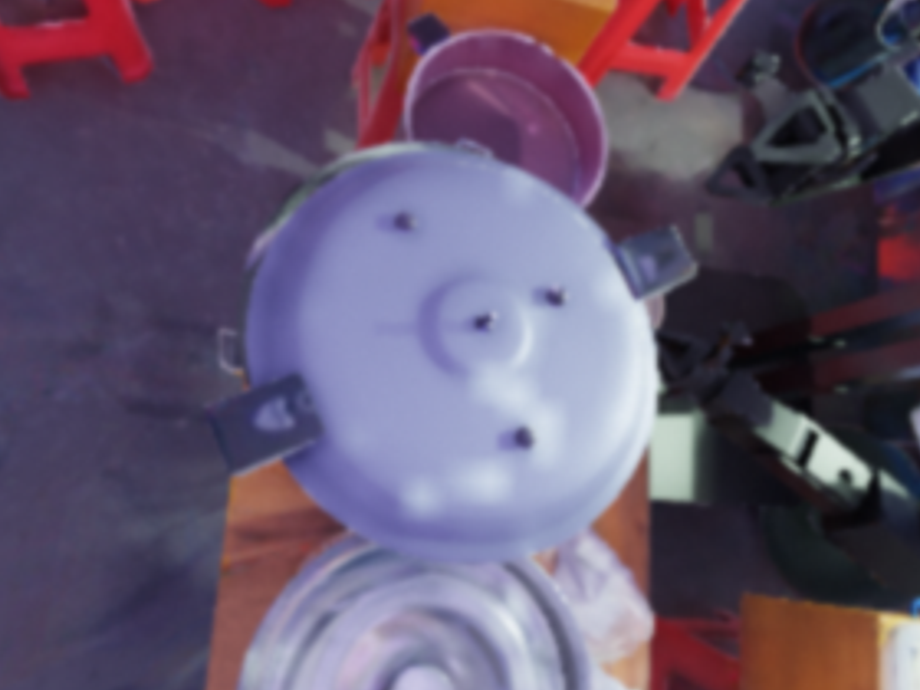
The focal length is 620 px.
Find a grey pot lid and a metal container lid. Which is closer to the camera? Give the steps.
Grey pot lid: pixel (405, 392), depth ≈ 46.1 cm
Metal container lid: pixel (372, 665), depth ≈ 55.9 cm
Depths: 46.1 < 55.9
Answer: grey pot lid
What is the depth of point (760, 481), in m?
1.553
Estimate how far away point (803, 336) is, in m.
1.245
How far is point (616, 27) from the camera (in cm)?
172.2
